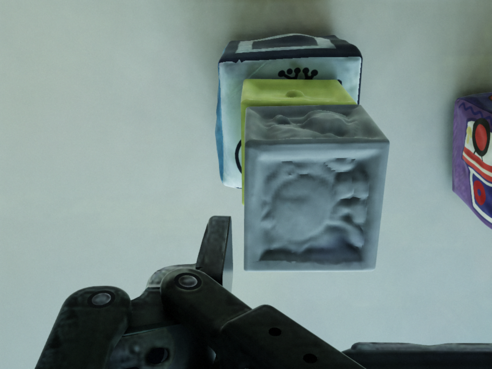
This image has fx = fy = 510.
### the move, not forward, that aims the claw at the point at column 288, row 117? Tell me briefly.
0.8 in left and 0.8 in up.

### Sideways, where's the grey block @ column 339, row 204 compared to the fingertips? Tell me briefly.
0.1 in left.

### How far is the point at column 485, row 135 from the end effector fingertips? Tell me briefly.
7.4 in from the fingertips.

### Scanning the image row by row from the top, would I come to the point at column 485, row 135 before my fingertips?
Yes.

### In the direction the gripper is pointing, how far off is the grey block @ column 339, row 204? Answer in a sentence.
The grey block @ column 339, row 204 is 1.0 in ahead.

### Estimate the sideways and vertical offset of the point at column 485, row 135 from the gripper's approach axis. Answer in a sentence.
Move the gripper 4.2 in right and 0.4 in down.

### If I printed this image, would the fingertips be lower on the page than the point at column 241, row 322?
No.

